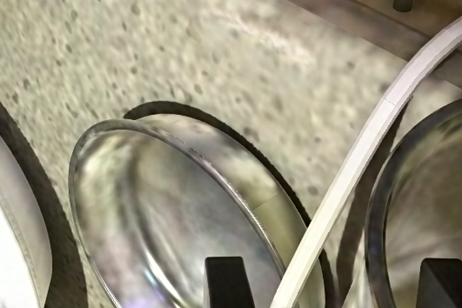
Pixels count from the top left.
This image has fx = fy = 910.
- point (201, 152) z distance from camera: 326 mm
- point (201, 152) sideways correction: 17 mm left
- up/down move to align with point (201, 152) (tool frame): 16 mm down
